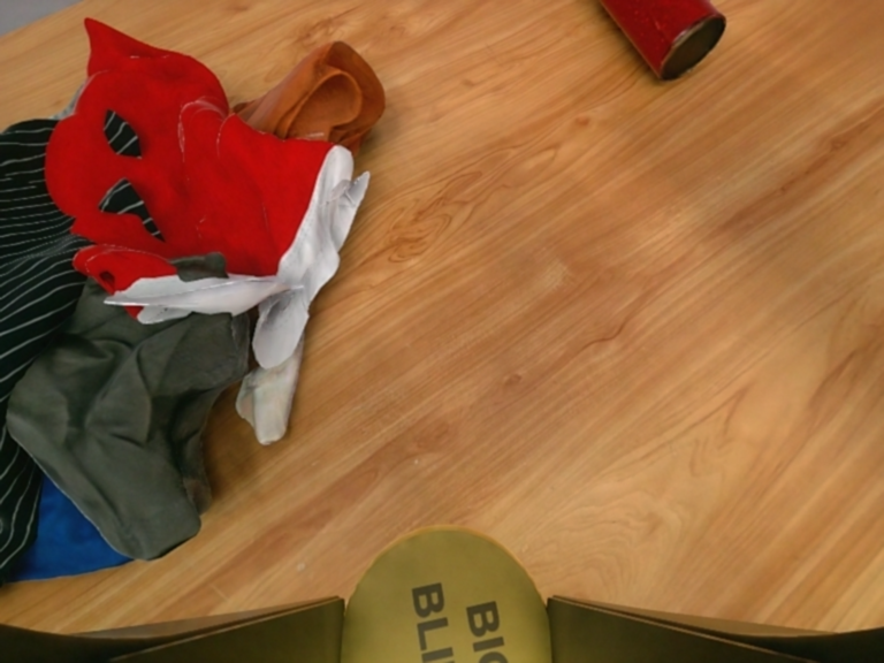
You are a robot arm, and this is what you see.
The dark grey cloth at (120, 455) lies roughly thirteen centimetres from the fingertips.
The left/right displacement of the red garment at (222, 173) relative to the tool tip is eleven centimetres left.
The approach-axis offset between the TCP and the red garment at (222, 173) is twelve centimetres.
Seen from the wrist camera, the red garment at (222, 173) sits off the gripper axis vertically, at thirteen centimetres up.
